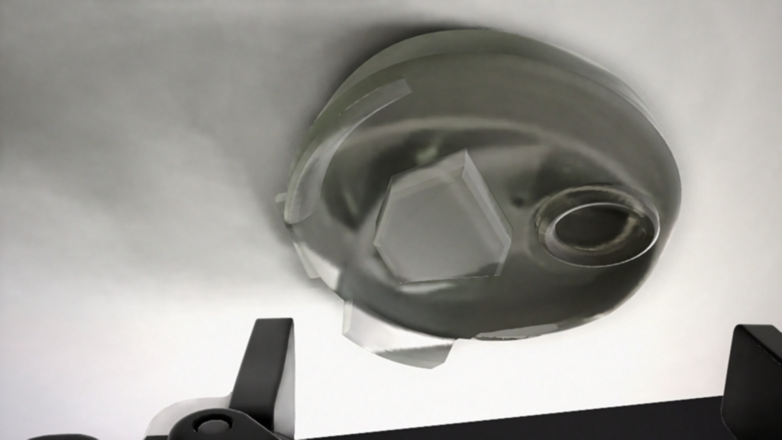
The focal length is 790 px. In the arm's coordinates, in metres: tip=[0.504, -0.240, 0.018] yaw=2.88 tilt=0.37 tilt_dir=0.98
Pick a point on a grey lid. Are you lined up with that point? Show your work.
Grey lid: at (543, 154)
Going straight down, the gripper lands at: (499, 258)
Gap right in the picture ~ 0.007 m
Gap up in the picture ~ 0.030 m
Picture right, in the arm's axes = (cos(yaw), sin(yaw)) = (cos(2.88), sin(2.88)) = (-0.966, 0.259)
Picture up, in the arm's axes = (-sin(yaw), cos(yaw)) = (-0.259, -0.966)
Move = gap right * picture right + gap up * picture up = 0.007 * (-0.966, 0.259) + 0.030 * (-0.259, -0.966) = (-0.015, -0.027) m
Target = tip + move = (0.504, -0.240) + (-0.015, -0.027) = (0.489, -0.267) m
Length of the move = sqrt((-0.015)**2 + (-0.027)**2) = 0.031 m
Lined up (within 0.02 m)? 0.031 >= 0.02, so no
